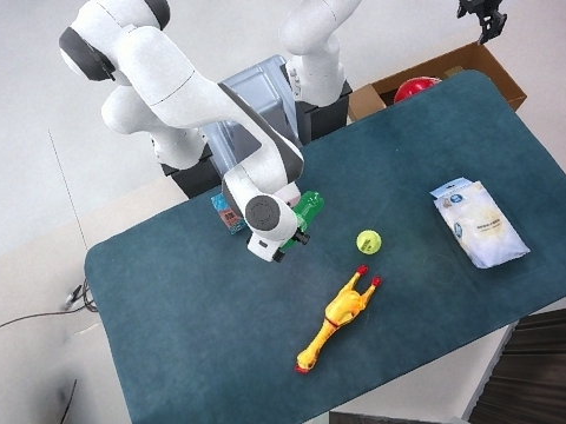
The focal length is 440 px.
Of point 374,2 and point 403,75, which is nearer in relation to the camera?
point 403,75

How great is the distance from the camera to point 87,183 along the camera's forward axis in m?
2.261

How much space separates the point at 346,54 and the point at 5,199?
199.6 centimetres

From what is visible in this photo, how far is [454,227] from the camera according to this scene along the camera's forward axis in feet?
4.103

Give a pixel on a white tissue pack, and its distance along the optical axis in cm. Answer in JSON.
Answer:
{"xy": [475, 225], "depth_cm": 120.1}

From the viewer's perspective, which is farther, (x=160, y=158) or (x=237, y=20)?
(x=237, y=20)

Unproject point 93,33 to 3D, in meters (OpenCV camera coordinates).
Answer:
(-0.327, -0.309, 0.736)

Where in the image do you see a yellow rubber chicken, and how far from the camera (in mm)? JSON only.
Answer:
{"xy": [336, 318], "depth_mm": 1173}

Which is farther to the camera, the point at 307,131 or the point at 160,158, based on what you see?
the point at 307,131

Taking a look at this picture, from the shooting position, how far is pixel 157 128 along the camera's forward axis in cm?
116.7

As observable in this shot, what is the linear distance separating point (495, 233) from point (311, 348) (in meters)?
0.570

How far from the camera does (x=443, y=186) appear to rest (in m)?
1.303

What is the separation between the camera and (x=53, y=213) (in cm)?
222.1

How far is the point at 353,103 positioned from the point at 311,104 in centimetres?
45.4

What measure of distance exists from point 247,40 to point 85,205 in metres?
1.270

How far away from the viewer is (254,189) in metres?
0.868

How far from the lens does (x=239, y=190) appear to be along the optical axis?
87.9 centimetres

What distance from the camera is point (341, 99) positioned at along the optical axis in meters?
1.451

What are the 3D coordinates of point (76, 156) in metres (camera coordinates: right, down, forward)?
(-1.129, -0.306, 2.320)
